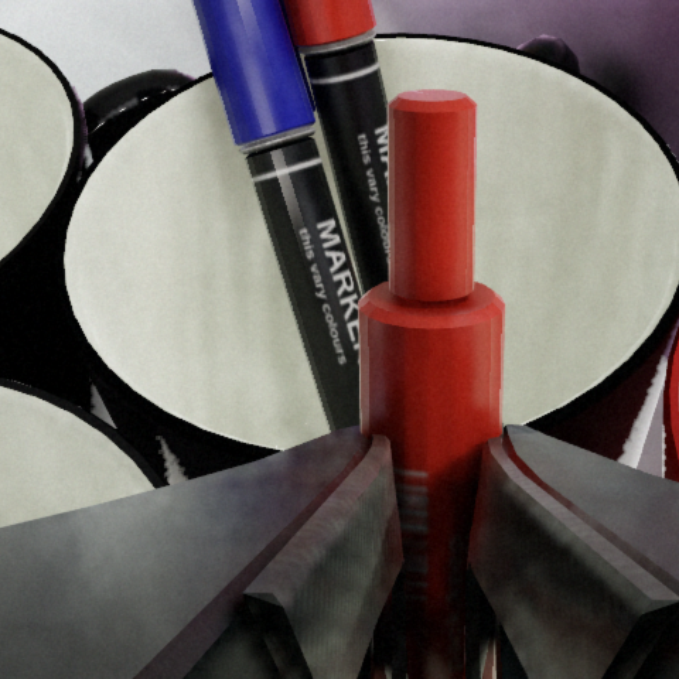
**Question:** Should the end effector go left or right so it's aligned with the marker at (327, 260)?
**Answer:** For the marker at (327, 260), it's left.

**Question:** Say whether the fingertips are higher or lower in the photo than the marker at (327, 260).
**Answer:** The fingertips are lower in the photo.

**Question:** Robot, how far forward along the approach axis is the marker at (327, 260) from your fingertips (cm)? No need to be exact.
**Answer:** About 11 centimeters.

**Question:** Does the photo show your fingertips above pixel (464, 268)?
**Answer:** No.

